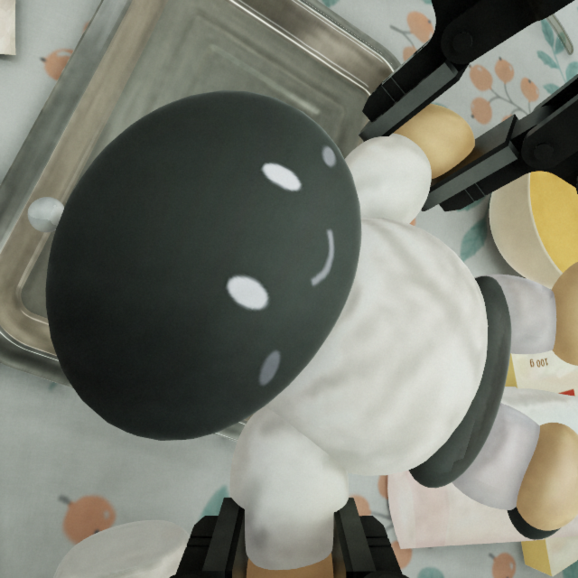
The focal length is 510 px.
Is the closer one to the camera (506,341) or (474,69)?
(506,341)

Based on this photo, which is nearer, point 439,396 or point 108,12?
point 439,396

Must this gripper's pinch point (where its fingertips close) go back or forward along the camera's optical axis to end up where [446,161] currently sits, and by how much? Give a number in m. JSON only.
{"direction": "forward", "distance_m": 0.024}

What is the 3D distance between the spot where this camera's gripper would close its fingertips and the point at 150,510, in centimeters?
13.6

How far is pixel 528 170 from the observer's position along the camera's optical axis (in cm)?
15.7

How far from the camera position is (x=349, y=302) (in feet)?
0.434

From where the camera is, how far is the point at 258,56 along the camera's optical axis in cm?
30.2

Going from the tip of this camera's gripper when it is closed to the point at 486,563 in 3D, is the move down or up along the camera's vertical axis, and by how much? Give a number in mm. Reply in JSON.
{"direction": "down", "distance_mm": 110}

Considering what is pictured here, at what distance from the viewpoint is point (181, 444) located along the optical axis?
0.262 m

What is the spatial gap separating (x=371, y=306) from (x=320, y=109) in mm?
219

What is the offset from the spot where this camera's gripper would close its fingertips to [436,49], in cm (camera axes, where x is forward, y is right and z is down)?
(0.5, 4.3, -14.0)

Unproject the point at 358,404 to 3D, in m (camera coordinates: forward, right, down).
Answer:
(0.129, 0.018, 0.029)

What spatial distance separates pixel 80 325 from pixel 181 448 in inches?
6.99

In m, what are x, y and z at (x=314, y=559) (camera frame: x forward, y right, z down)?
(0.135, 0.007, 0.072)

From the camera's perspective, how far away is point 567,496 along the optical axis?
0.444ft

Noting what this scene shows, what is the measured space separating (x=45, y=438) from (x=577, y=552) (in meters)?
0.338

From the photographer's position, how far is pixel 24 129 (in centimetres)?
24.8

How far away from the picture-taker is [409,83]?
0.156 meters

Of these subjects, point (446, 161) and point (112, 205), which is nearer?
point (112, 205)

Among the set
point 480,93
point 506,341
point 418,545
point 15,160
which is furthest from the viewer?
point 480,93

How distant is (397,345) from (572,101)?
0.082 metres

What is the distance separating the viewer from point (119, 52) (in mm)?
260

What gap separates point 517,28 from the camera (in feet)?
0.430

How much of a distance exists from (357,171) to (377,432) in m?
0.080

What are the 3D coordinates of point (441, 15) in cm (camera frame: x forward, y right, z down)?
(14.1, 4.2, -7.6)

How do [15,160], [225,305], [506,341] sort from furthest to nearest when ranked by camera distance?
[15,160] → [506,341] → [225,305]
